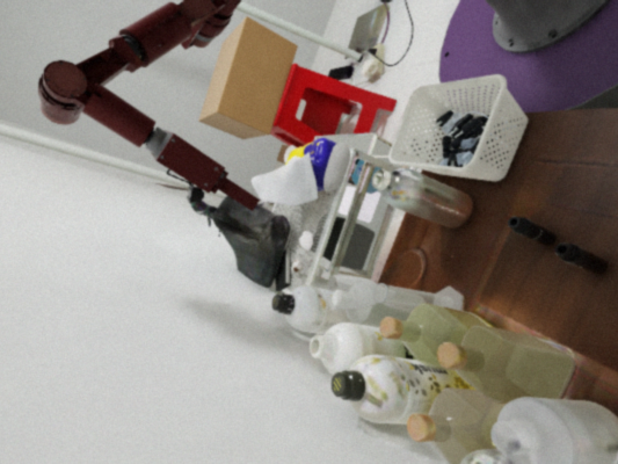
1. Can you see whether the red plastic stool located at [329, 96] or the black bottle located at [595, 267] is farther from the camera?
the red plastic stool
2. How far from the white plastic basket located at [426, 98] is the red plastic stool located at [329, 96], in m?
1.17 metres
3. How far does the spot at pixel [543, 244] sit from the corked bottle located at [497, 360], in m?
0.20 metres
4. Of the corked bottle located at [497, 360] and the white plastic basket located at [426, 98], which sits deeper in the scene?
the white plastic basket
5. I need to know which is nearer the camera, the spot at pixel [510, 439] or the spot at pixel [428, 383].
the spot at pixel [510, 439]
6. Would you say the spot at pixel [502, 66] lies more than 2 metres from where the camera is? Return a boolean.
false
